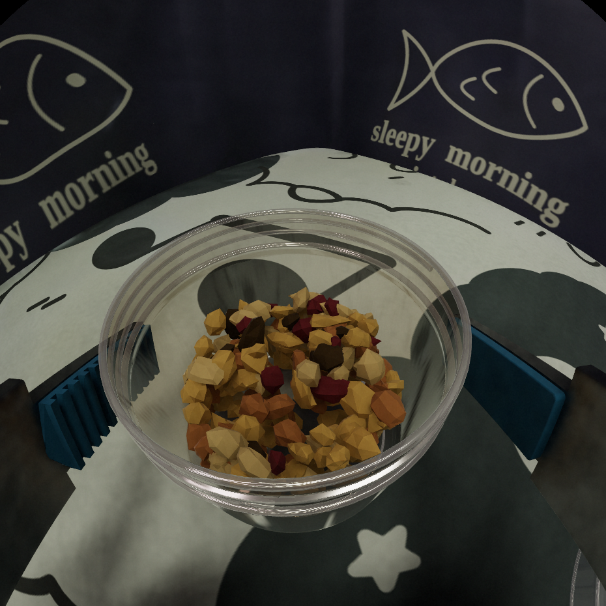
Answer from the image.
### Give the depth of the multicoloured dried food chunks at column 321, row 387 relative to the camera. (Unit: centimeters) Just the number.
7.6

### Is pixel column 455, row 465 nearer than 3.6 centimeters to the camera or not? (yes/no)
no

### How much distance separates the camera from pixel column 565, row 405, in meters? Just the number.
0.037

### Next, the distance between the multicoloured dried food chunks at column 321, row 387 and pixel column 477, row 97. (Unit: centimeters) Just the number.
34.7

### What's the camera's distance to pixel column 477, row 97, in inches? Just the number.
9.2

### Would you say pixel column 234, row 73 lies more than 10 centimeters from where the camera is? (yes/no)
yes

